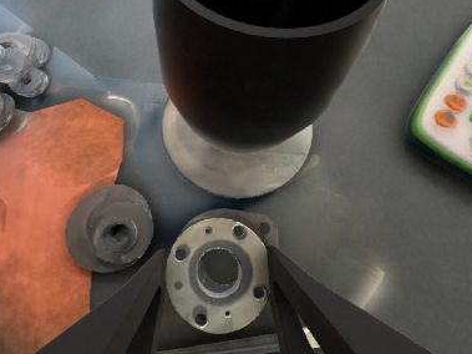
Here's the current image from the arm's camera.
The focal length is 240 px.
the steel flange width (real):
45 mm
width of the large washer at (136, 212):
37 mm
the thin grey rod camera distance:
125 mm
